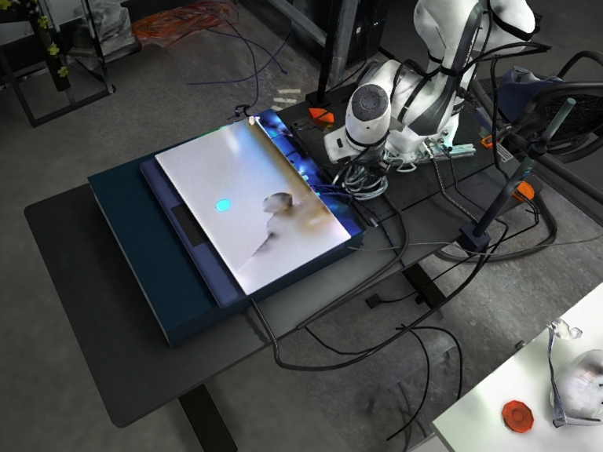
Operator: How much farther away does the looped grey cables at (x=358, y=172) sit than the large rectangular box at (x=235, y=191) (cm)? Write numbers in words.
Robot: Nineteen centimetres.
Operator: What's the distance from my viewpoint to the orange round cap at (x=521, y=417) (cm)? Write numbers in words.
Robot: One hundred four centimetres.
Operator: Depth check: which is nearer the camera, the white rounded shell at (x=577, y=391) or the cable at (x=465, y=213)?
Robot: The white rounded shell.
